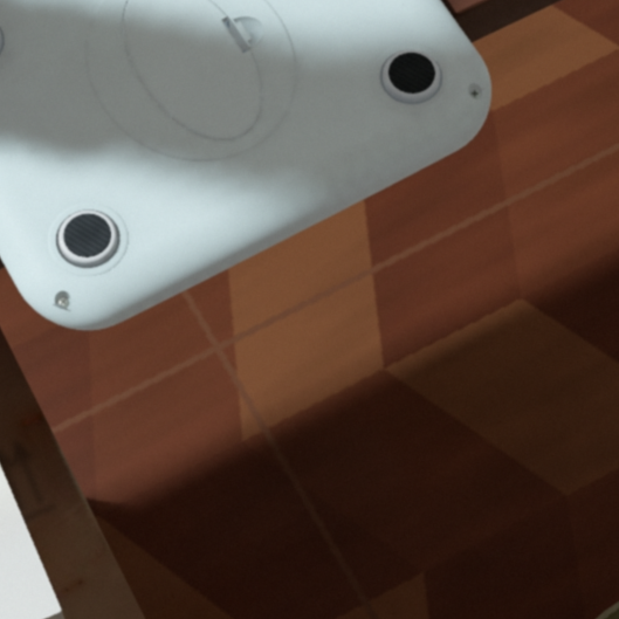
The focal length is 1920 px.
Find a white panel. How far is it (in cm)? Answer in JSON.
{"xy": [174, 32], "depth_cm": 66.0}
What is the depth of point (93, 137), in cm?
64.6
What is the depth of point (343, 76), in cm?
65.1
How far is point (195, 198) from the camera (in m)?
0.635
